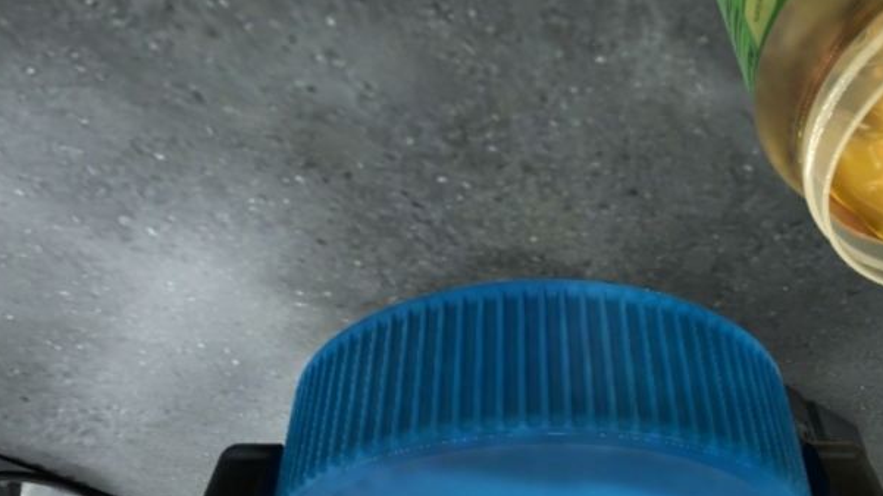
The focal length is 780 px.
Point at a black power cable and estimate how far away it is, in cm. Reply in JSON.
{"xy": [80, 489], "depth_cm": 44.8}
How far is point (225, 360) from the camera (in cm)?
36.5
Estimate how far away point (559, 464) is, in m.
0.088
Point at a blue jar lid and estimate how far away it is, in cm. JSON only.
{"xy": [660, 418], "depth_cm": 8.1}
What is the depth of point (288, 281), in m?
0.322
